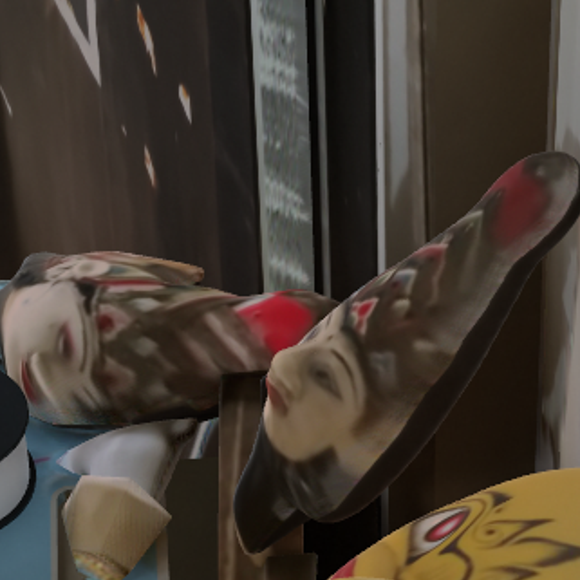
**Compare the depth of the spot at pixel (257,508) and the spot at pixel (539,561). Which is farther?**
spot at pixel (257,508)

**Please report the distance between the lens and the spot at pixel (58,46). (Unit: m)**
1.94

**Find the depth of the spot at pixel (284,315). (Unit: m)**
1.51

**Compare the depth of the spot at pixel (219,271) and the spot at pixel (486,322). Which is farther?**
spot at pixel (219,271)

